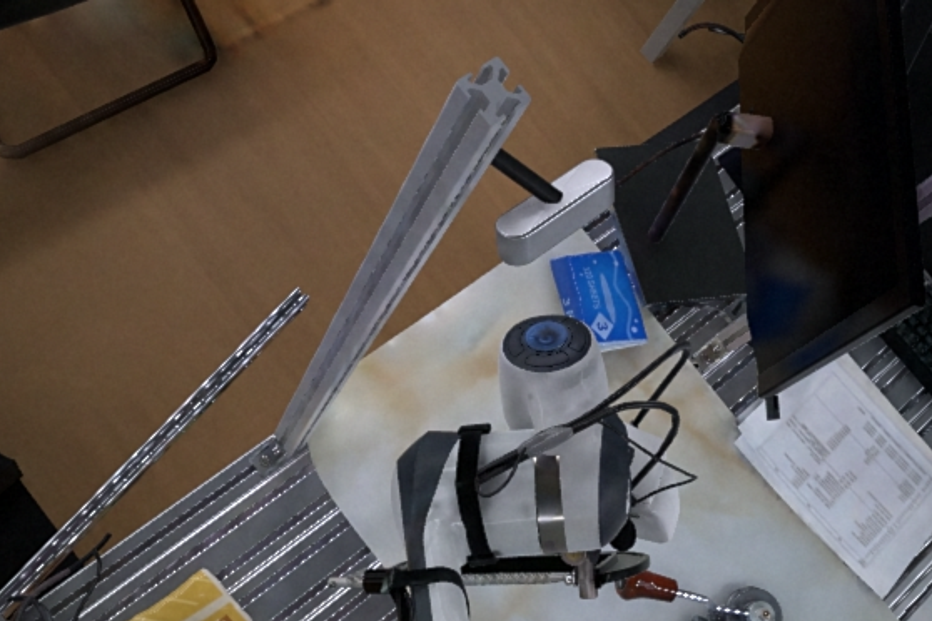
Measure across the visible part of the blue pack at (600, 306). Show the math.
Physical size ≈ 12.9 cm
Opposite edges: (584, 253), (613, 348)
Apparent size = √((613 - 584)² + (348 - 253)²) = 99 px
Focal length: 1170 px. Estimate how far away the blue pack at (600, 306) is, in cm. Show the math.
Distance from the camera = focal length × physical size / apparent size = 1170 × 12.9 / 99 = 152.5 cm
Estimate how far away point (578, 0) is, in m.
2.639
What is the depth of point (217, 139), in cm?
228.6
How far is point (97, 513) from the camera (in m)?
1.357
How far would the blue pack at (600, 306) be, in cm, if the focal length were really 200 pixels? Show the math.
Distance from the camera = focal length × physical size / apparent size = 200 × 12.9 / 99 = 26.1 cm
